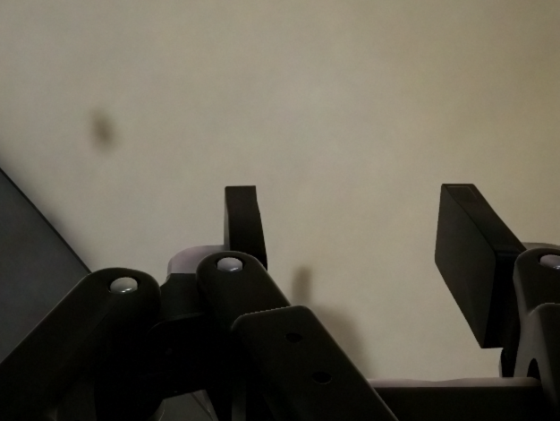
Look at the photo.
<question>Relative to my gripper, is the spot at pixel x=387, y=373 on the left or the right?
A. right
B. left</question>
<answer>A. right</answer>
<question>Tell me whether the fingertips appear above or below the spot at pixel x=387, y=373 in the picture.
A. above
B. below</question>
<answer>A. above</answer>
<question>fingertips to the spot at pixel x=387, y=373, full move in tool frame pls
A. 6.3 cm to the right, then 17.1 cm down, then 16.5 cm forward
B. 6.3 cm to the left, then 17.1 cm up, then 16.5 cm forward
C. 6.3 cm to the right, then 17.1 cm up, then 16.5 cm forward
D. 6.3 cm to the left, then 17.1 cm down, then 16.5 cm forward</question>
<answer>A. 6.3 cm to the right, then 17.1 cm down, then 16.5 cm forward</answer>
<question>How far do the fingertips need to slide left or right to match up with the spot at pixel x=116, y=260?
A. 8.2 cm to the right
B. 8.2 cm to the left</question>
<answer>B. 8.2 cm to the left</answer>
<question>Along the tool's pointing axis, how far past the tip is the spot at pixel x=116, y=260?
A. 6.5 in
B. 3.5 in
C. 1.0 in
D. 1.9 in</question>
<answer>A. 6.5 in</answer>
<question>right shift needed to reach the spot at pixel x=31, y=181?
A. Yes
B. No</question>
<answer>B. No</answer>
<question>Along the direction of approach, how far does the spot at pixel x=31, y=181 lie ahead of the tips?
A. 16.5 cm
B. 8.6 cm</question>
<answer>A. 16.5 cm</answer>
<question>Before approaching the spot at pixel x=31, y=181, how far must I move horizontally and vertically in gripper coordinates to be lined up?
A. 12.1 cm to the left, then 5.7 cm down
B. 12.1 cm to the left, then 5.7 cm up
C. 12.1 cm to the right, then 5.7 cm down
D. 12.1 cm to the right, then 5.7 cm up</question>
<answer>A. 12.1 cm to the left, then 5.7 cm down</answer>
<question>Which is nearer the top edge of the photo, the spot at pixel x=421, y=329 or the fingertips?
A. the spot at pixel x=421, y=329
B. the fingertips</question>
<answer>B. the fingertips</answer>
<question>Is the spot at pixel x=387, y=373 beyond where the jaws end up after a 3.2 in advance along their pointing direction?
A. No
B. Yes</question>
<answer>B. Yes</answer>
